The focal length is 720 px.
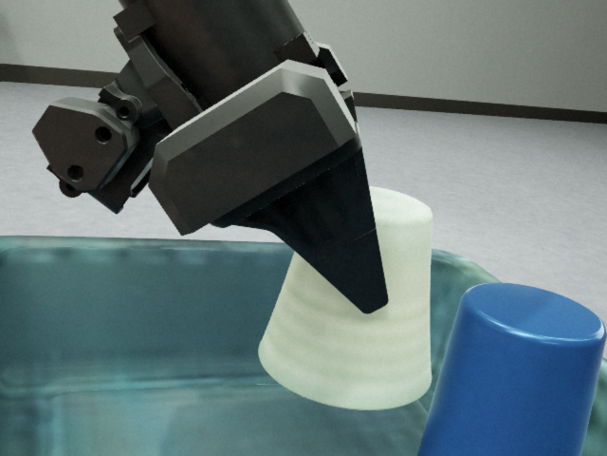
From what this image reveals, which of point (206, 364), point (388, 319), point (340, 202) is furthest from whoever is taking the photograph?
point (206, 364)

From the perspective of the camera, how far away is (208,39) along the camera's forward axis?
26.0 centimetres

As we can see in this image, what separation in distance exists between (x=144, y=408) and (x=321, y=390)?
103 millimetres

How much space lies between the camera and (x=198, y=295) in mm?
389

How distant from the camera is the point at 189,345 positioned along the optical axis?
394mm

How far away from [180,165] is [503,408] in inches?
5.13

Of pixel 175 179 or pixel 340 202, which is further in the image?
pixel 340 202

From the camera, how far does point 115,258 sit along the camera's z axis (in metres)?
0.37

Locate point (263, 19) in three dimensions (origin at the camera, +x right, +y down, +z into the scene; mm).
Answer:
(-15, -76, 263)

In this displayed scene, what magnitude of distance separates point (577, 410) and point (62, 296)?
0.25m

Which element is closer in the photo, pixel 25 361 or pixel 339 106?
pixel 339 106

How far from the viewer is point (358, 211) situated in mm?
258

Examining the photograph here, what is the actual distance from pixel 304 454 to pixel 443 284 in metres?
0.14

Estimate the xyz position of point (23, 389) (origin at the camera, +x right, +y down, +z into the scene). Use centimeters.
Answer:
(-13.8, 8.0, 35.3)

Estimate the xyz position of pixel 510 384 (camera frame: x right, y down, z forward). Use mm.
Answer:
(67, 51, 233)

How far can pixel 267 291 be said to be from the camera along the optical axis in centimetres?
40.0

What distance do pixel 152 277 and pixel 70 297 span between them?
4.2cm

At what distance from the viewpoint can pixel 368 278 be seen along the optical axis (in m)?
0.27

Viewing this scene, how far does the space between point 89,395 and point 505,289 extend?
20.8 cm

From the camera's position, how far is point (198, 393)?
366 millimetres

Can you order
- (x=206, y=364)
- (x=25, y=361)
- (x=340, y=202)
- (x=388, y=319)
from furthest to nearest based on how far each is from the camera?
(x=206, y=364) → (x=25, y=361) → (x=388, y=319) → (x=340, y=202)

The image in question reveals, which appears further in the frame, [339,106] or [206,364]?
[206,364]

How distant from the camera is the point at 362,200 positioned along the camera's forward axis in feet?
0.84
